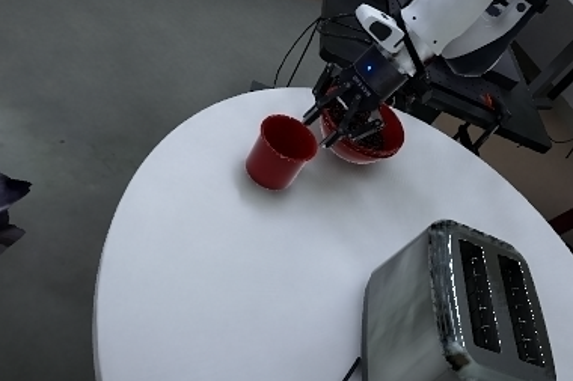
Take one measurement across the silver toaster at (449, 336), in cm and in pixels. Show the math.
Actual size ~ 22.7 cm
Edges: (361, 356), (544, 316)
Size in the image = sqrt((544 - 361)**2 + (356 - 316)**2) = 187 px
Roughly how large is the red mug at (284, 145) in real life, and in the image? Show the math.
Actual size ~ 11.5 cm
Edges: (263, 188), (297, 120)
Size in the image = sqrt((297 - 263)**2 + (188 - 120)**2) = 76 px
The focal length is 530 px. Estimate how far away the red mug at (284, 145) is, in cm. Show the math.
Distance = focal length * actual size / size in the image = 530 * 11.5 / 76 = 80.2 cm
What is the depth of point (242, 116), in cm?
88.5
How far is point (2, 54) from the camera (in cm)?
166.9
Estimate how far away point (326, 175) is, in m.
0.890
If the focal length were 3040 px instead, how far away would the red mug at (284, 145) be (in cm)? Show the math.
Distance = focal length * actual size / size in the image = 3040 * 11.5 / 76 = 460.0 cm
